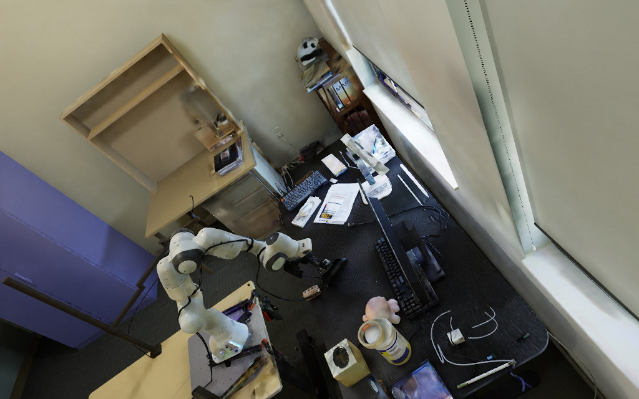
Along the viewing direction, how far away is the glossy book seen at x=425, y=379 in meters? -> Estimated at 1.43 m.
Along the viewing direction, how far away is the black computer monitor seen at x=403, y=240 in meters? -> Estimated at 1.62 m.
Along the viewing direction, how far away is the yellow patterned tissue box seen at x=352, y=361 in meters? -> Estimated at 1.53 m.
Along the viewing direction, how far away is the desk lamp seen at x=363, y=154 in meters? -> Estimated at 1.89 m.
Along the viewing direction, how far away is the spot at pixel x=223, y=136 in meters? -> Estimated at 3.48 m.
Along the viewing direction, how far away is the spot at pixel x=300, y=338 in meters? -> Estimated at 2.65 m.
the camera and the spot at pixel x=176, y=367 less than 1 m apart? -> no
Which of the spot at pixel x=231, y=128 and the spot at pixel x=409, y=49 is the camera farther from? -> The spot at pixel x=231, y=128 is the more distant one.
